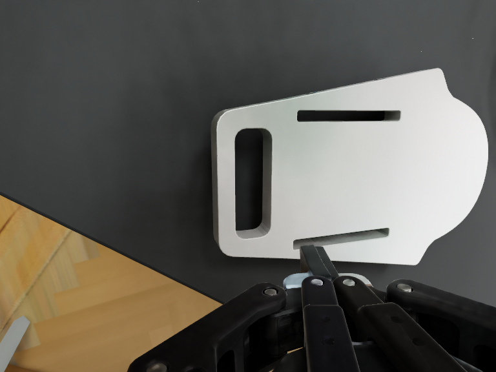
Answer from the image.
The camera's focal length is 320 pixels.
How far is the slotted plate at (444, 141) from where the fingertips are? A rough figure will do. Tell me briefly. Measured from the fingertips, the slotted plate at (444, 141) is 9 inches away.
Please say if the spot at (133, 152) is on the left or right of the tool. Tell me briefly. Relative to my fingers, the spot at (133, 152) is on my left.
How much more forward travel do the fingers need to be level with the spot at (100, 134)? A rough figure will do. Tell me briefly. Looking down the gripper's axis, the fingertips are behind the spot at (100, 134) by 4 inches.
